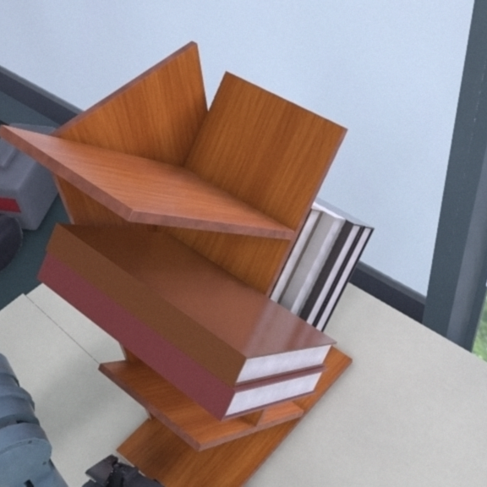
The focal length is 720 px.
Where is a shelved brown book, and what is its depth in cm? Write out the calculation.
Position in the image: (221, 314)
Endpoints: (65, 223), (296, 372)
Span in the image = √((296 − 65)² + (372 − 223)²) = 275 px
Physical span ≈ 24.3 cm
Depth = focal length × physical span ÷ span in the image = 720 × 24.3 ÷ 275 = 63.6 cm
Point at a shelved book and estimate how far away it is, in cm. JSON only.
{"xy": [330, 281], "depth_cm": 78.0}
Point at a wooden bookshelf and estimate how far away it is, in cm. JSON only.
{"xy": [182, 162], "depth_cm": 76.9}
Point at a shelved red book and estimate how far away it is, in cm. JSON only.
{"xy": [173, 369], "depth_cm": 56.7}
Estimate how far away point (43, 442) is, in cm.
58.7
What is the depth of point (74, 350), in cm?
107.2
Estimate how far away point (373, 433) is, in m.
0.96
